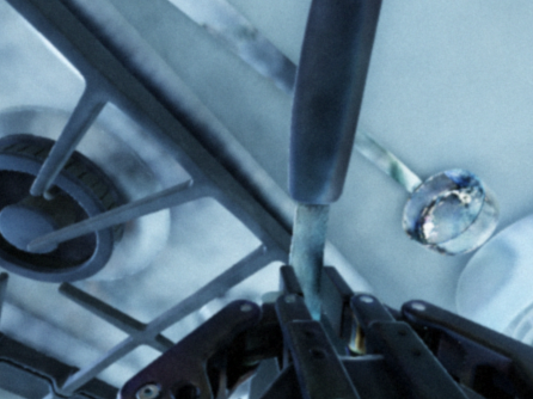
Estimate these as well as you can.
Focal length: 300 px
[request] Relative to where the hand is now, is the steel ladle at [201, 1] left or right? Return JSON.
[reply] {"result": "left"}
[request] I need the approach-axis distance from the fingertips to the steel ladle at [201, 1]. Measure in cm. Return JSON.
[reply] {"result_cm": 2.2}
